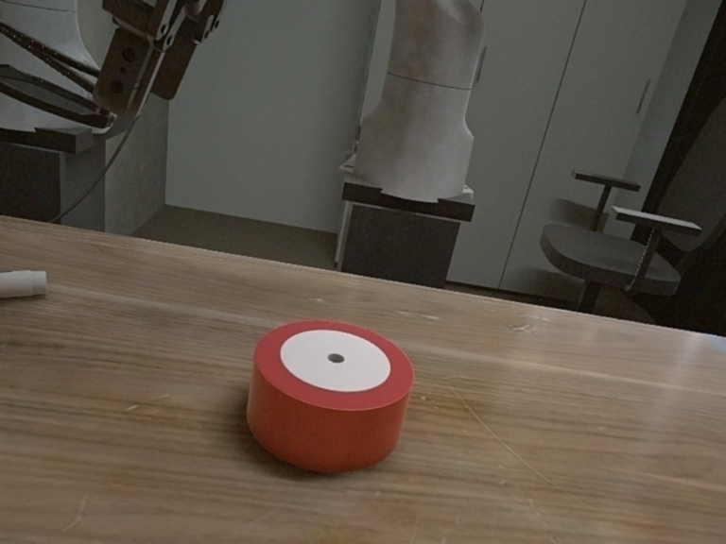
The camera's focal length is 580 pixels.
the depth at the surface at (x=388, y=235)?
(a) 74 cm
(b) 37 cm
(c) 9 cm
(d) 19 cm
=> a
Give me the range from the camera to the surface at (x=12, y=535).
(a) 22 cm
(b) 14 cm
=> a
which of the surface at (x=612, y=494) and the surface at (x=235, y=508) does the camera see from farther away
(a) the surface at (x=235, y=508)
(b) the surface at (x=612, y=494)
=> b
